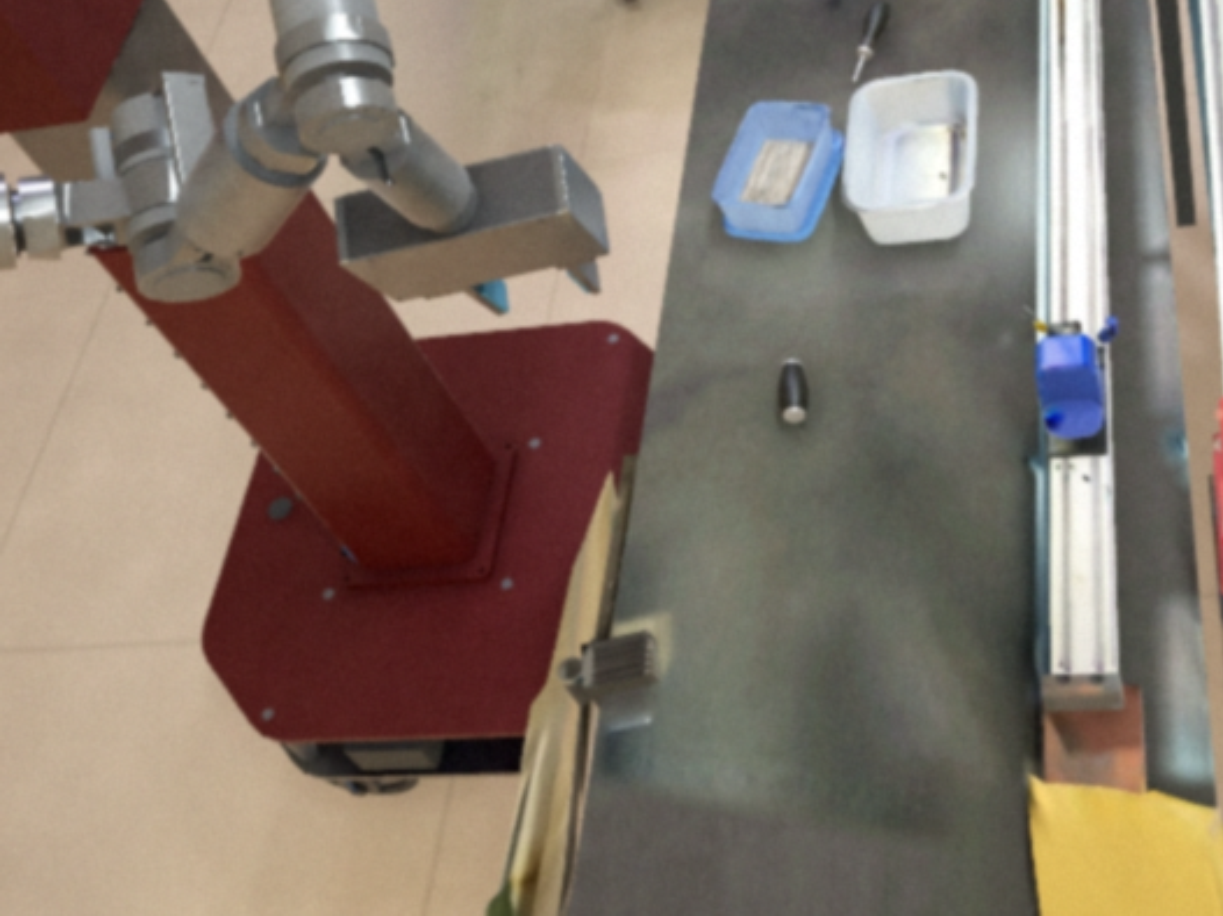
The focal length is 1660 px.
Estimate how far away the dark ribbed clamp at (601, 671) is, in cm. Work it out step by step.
Physical span ≈ 6.5 cm
Opposite edges: (565, 687), (656, 648)
Span in the image = √((656 − 565)² + (687 − 648)²) = 99 px
Depth = focal length × physical span ÷ span in the image = 1660 × 6.5 ÷ 99 = 109.0 cm
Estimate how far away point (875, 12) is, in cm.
141.0
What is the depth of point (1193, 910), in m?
0.902
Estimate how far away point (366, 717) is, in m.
1.673
